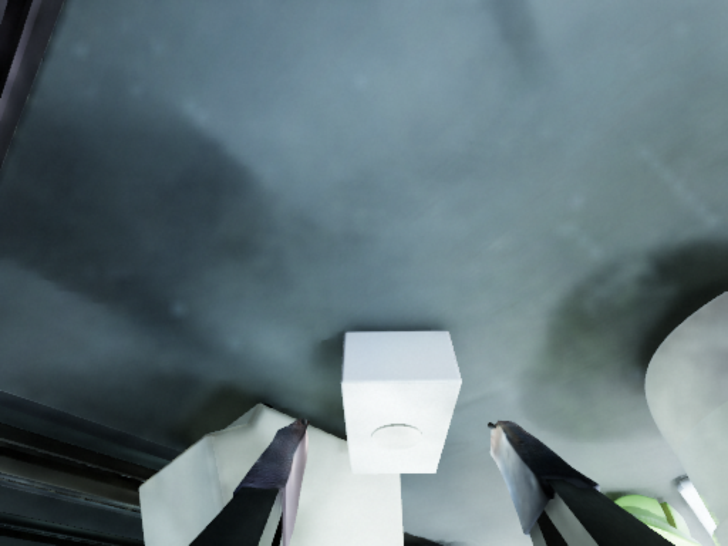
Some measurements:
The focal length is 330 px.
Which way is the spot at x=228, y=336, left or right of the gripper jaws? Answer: Left
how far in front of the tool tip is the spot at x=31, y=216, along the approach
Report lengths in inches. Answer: 0.5 in
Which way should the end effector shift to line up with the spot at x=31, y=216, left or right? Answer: Left
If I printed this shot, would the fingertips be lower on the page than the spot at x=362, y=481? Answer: No
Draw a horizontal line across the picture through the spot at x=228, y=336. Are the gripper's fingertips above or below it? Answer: Below
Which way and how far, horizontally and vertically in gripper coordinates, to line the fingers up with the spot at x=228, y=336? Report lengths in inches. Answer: Left 2.5 in and up 0.8 in
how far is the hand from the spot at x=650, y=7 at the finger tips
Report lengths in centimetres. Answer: 12.4 cm
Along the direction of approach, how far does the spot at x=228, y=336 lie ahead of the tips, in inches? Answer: 0.9 in
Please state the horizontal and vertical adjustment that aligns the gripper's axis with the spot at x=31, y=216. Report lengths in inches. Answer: Left 4.2 in and up 2.8 in
